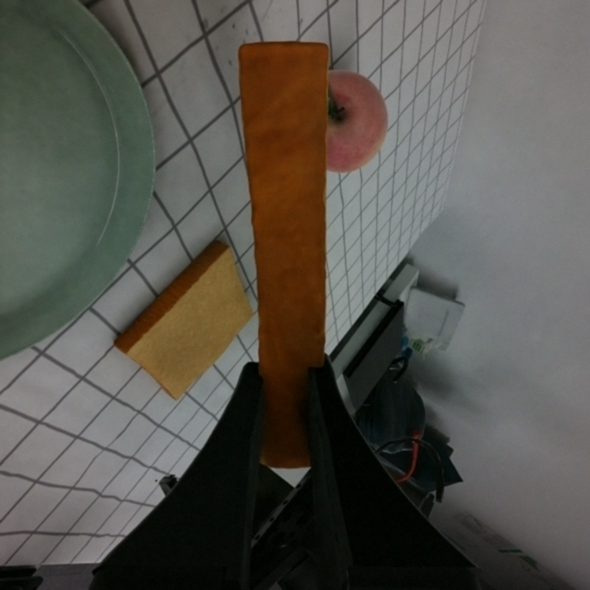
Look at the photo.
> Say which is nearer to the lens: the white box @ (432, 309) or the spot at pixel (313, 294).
The spot at pixel (313, 294) sits closer.
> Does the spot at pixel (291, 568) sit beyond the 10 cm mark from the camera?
yes
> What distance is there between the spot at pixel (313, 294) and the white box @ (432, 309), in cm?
My estimate is 115.6 cm.
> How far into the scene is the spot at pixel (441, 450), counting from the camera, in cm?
Maybe 191.9 cm.
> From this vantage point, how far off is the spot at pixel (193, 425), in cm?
Estimated at 51.4 cm.
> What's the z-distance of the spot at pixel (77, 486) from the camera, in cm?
Depth: 39.2 cm.
